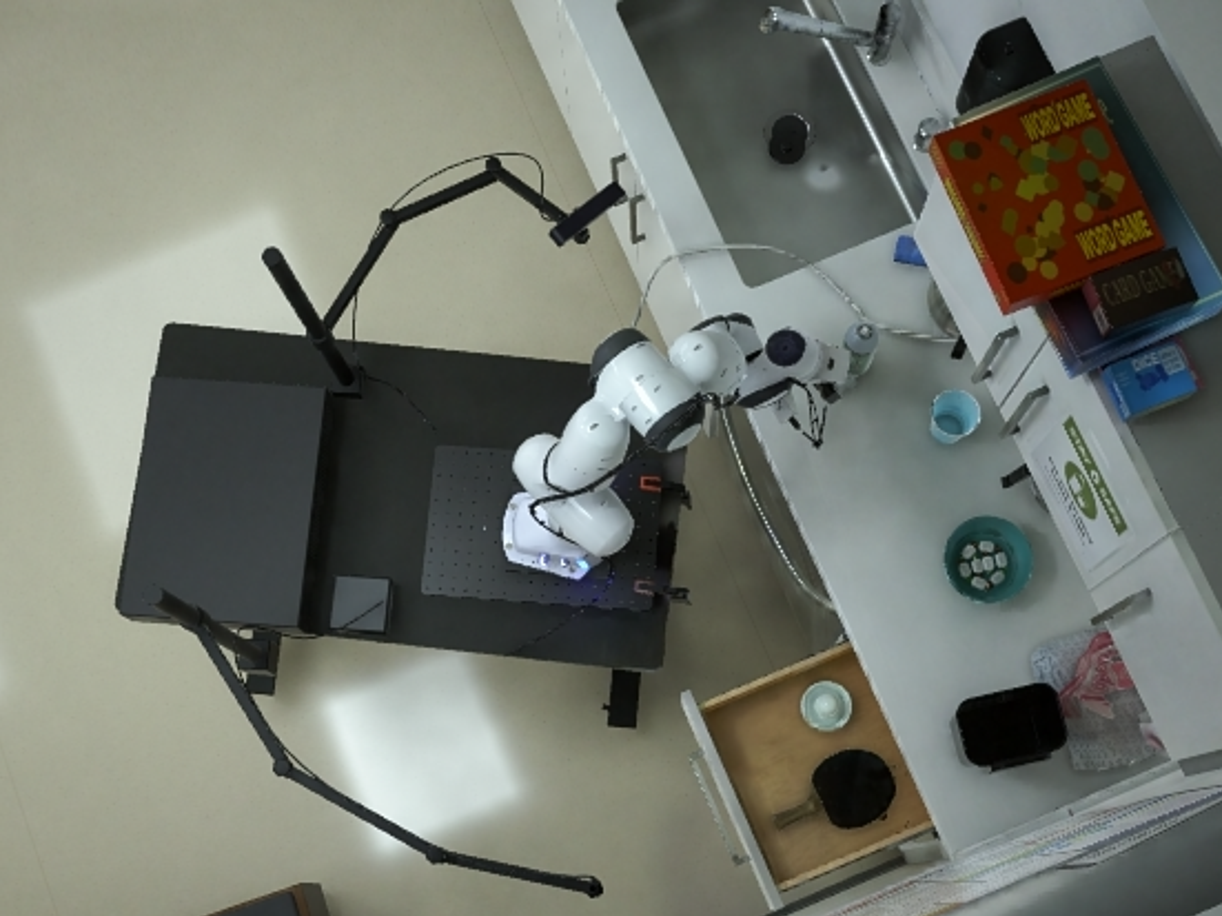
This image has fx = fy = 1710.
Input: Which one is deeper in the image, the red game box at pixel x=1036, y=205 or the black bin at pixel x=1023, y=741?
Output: the black bin
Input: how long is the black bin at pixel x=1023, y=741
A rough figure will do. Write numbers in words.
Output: twenty centimetres
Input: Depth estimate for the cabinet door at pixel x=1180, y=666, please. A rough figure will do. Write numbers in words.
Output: two hundred fifty-five centimetres
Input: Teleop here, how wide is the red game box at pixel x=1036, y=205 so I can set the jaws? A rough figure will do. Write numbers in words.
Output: twenty-four centimetres
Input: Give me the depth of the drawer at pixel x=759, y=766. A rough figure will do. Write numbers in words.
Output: three hundred forty-three centimetres
